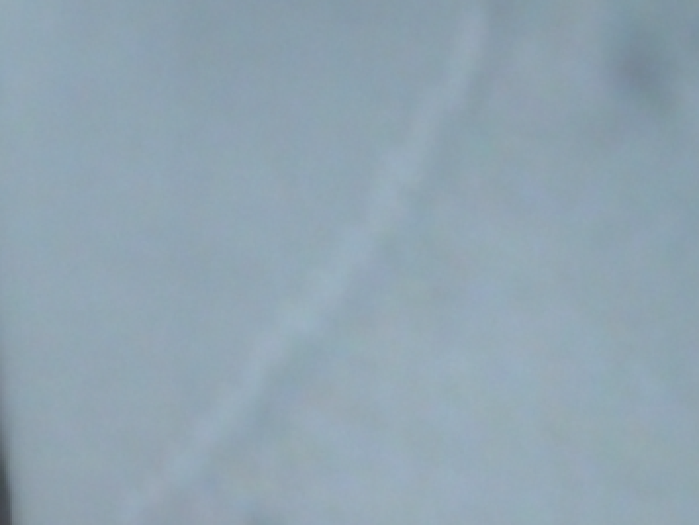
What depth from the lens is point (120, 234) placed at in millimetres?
147

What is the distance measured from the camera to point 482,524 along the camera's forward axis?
0.498 ft

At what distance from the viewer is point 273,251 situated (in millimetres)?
146

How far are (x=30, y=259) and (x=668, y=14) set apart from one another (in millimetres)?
48

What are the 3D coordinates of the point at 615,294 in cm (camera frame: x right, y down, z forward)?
(1.8, 0.2, 14.3)

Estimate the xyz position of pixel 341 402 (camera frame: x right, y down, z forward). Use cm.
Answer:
(-0.1, 1.0, 14.9)

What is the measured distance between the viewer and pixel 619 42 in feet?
0.448

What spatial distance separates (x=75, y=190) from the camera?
14.6 centimetres

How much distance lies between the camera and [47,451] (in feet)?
0.506

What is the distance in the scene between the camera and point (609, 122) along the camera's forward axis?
0.139 meters

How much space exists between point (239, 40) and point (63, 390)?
0.030m

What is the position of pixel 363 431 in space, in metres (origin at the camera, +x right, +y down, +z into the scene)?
(0.001, 0.012, 0.150)

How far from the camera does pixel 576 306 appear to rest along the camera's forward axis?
0.144 meters

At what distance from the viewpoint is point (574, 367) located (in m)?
0.146
